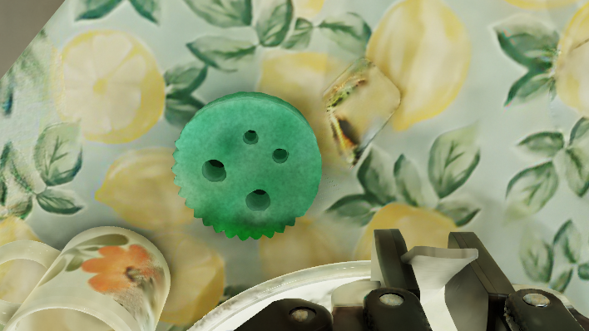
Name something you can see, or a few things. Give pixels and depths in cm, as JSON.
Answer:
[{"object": "green round scrubbing sponge", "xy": [296, 173], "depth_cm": 38.2}]

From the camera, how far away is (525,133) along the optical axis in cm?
40.8

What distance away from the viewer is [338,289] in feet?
0.45

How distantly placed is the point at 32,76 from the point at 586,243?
40.1 cm

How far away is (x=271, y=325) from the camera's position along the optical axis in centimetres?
11.3

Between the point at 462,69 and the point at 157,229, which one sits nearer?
the point at 462,69

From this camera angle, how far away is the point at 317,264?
0.45m

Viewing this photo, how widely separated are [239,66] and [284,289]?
0.15 metres

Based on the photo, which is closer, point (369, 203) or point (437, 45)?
point (437, 45)

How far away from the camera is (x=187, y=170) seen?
38.2cm

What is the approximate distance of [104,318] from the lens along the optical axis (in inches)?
13.73

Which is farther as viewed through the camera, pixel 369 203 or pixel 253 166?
pixel 369 203

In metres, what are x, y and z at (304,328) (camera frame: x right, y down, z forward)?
(0.002, 0.030, 0.112)

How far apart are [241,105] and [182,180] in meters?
0.06

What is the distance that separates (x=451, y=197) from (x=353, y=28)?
13.7 cm

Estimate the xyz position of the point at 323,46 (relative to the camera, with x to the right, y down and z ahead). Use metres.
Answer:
(0.018, -0.076, 0.391)

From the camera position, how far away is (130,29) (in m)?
0.39

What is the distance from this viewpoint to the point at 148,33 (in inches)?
15.37
